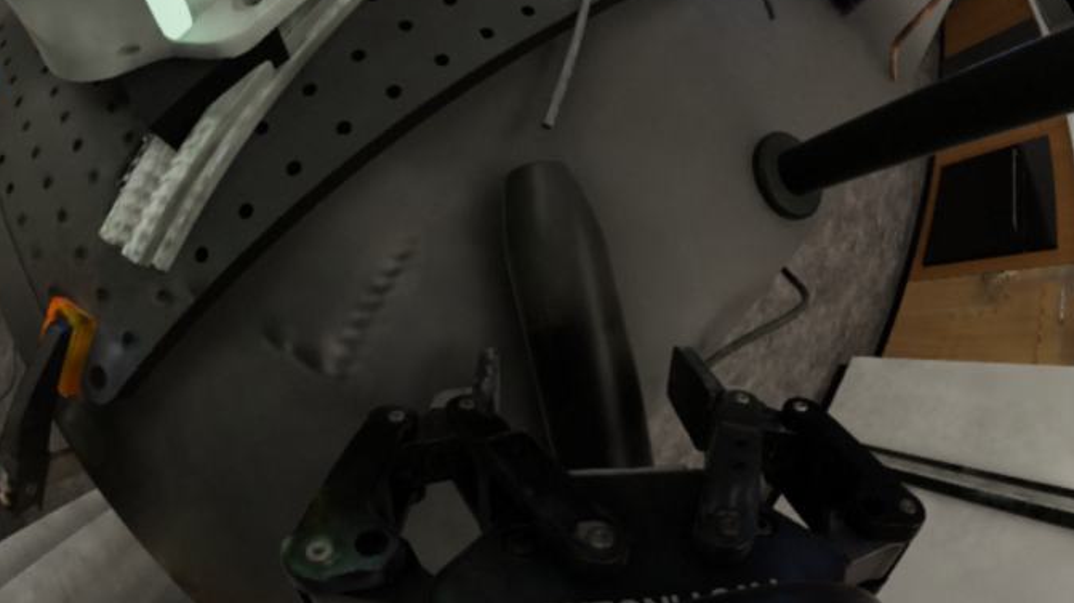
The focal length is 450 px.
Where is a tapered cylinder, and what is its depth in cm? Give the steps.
Pixel: (562, 291)
Edge pixels: (523, 330), (622, 306)
Span in pixels = sqrt((622 - 523)^2 + (330 - 306)^2) = 102 px
True span: about 3.7 cm
Depth = focal length * true span / span in pixels = 450 * 3.7 / 102 = 16.3 cm
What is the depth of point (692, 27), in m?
0.20
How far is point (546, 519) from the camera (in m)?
0.08
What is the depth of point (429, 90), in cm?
16.6
